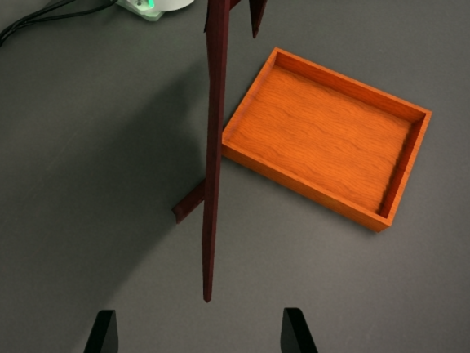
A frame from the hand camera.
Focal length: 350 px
The three-part move needed to put the fingertips on point (265, 341) is 0.096 m to the right, 0.284 m down and 0.259 m forward.
Point (86, 283) sits 0.423 m from the gripper's fingertips.
The forward offset of point (84, 314) from the gripper's fingertips along the gripper's pointing direction is 0.286 m.
Measured left/right from the fingertips, point (84, 314) sits 0.162 m to the left.
